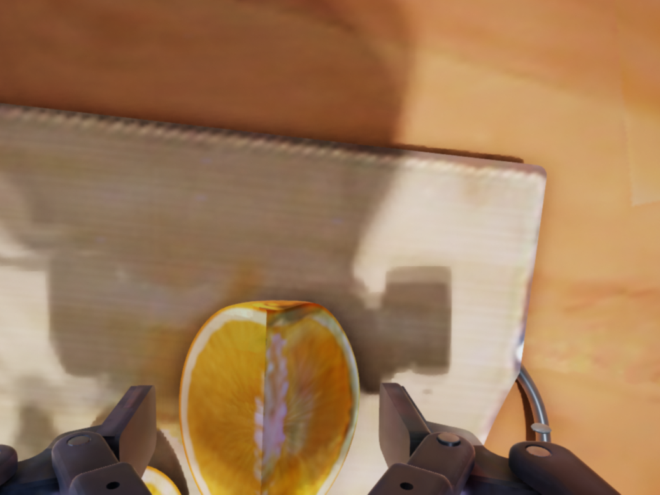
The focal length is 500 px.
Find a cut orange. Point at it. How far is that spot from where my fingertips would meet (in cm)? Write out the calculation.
Where the fingertips would meet: pixel (267, 403), depth ≈ 17.4 cm
Cut orange: pixel (253, 402), depth ≈ 15.2 cm
Forward = object depth - fingertip depth = 15.2 - 17.4 = -2.2 cm
Right of the fingertips ≈ -0.4 cm
Down from the fingertips ≈ -0.7 cm
Total distance = √(forward² + right² + down²) = √((-2.2)² + (-0.4)² + (-0.7)²) = 2.3 cm
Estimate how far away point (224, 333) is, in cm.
16.0
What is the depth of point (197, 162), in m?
0.183
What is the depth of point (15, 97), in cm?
19.8
